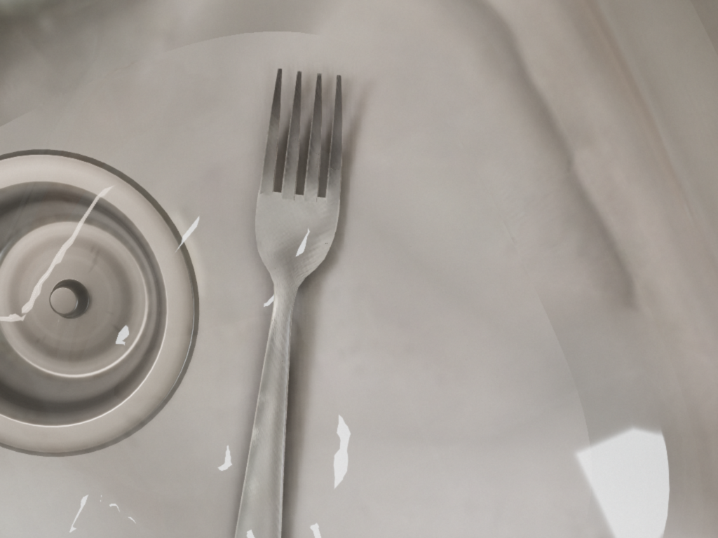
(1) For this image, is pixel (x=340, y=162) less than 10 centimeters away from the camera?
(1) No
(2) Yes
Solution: (1)
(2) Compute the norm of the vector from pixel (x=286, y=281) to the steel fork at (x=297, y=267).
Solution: 0.5 centimeters
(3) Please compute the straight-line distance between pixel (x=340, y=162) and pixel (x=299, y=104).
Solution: 2.0 centimeters
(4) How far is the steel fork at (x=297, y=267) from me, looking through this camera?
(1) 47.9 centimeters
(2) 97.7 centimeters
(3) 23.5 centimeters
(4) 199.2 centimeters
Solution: (3)
